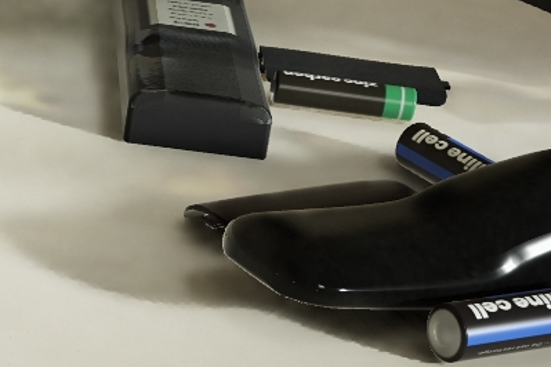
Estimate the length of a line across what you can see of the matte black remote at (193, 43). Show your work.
Real size ≈ 4.2 cm
Edges: (117, 51), (253, 38)
Size in the image = √((253 - 117)² + (51 - 38)²) = 137 px
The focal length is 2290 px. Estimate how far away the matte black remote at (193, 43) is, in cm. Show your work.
Depth = focal length × real size / size in the image = 2290 × 4.2 / 137 = 70.2 cm
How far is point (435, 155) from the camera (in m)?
0.644
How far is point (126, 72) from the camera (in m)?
0.668
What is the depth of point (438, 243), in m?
0.553
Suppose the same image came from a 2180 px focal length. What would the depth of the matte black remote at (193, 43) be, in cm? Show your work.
Depth = focal length × real size / size in the image = 2180 × 4.2 / 137 = 66.8 cm
